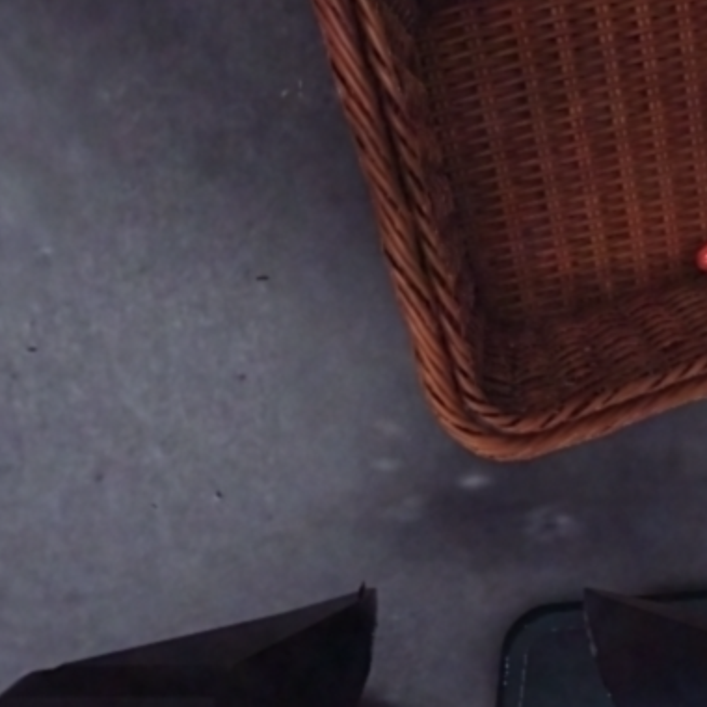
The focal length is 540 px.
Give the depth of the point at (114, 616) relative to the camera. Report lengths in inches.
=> 9.8 inches
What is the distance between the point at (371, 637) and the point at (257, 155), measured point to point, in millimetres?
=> 177 millimetres
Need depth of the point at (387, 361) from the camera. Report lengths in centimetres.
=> 23.9 centimetres
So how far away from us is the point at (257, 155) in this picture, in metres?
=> 0.223 metres
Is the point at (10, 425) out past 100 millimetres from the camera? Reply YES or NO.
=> YES
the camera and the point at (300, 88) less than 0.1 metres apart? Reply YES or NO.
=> NO
